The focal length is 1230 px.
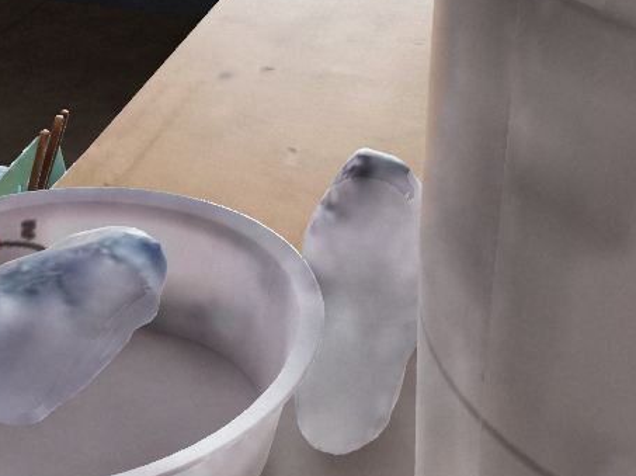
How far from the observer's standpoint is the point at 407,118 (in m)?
0.826

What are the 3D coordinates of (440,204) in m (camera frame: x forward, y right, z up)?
(0.331, 0.033, 0.009)

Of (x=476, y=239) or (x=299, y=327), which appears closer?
(x=476, y=239)

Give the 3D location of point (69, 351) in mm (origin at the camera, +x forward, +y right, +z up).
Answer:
(507, -99, -46)

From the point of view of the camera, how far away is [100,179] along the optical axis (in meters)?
0.766

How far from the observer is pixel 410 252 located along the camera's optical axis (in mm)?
571

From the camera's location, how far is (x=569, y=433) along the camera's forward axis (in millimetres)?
298

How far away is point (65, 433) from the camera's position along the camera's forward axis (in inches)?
23.30

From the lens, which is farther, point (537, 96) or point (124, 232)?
point (124, 232)

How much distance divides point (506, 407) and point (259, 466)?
0.251 metres

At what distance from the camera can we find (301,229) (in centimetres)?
71.2

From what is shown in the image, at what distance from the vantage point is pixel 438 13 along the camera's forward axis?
1.047ft

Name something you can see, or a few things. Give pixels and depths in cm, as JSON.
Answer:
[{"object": "enamel basin", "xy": [166, 371], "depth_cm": 62.8}]

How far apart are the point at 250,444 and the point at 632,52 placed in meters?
0.312

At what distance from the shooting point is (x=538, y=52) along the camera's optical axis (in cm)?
26.6

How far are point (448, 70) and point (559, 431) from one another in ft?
0.310
